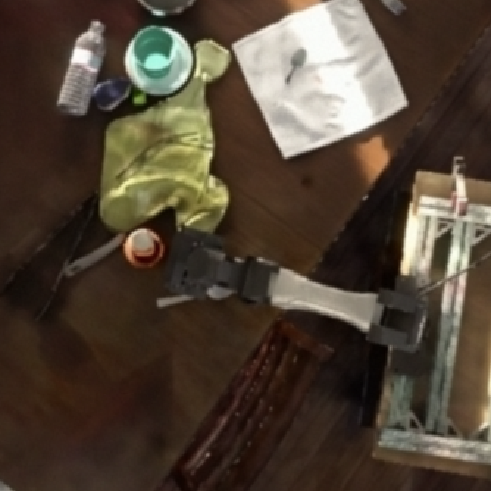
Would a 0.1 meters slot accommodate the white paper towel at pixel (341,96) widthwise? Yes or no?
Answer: No.
